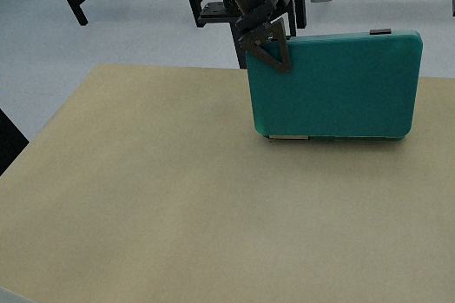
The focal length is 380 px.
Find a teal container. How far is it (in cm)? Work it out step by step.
Position in the image: (378, 95)
Edge pixels: (249, 85), (417, 85)
Span in the image = 417 - 249 = 168 px
True span ~ 24.7 cm
Depth = focal length * true span / span in the image = 380 * 24.7 / 168 = 55.9 cm
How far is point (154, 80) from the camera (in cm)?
91.7
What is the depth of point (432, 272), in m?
0.483
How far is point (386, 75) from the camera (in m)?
0.540
